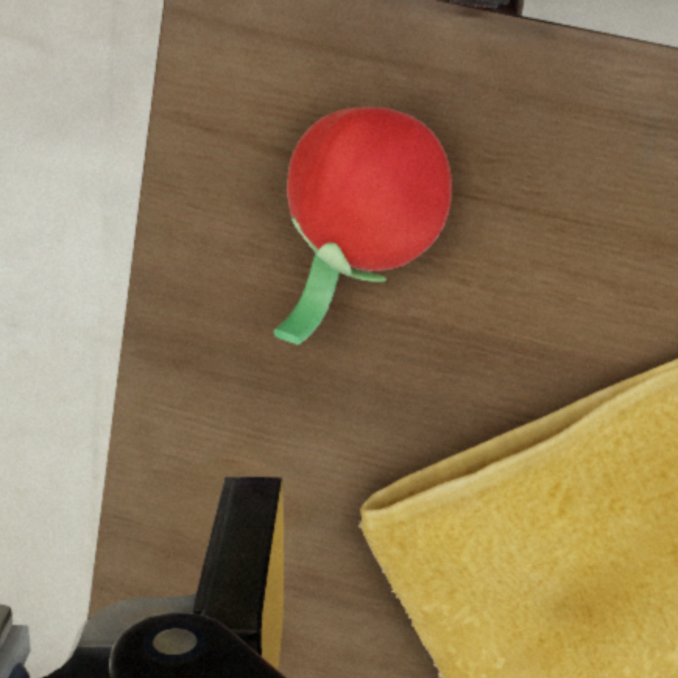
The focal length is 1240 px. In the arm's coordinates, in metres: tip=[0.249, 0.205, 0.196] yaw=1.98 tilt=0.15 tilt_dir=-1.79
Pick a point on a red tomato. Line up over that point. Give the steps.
Red tomato: pixel (367, 203)
Spot straight below the gripper: (539, 232)
Gap right in the picture ≈ -0.054 m
Gap up in the picture ≈ 0.015 m
Picture right, in the arm's axes = (cos(yaw), sin(yaw)) = (cos(1.98), sin(1.98)) = (-0.398, 0.917)
Picture up, in the arm's axes = (-sin(yaw), cos(yaw)) = (-0.917, -0.398)
Move = gap right × picture right + gap up × picture up = -0.054 × (-0.398, 0.917) + 0.015 × (-0.917, -0.398) = (0.008, -0.055) m
New position = tip + move = (0.249, 0.205) + (0.008, -0.055) = (0.257, 0.150) m
Length of the move = √(0.008² + (-0.055)²) = 0.056 m
Lined up before moving (within 0.02 m)? 0.056 ≥ 0.02, so no
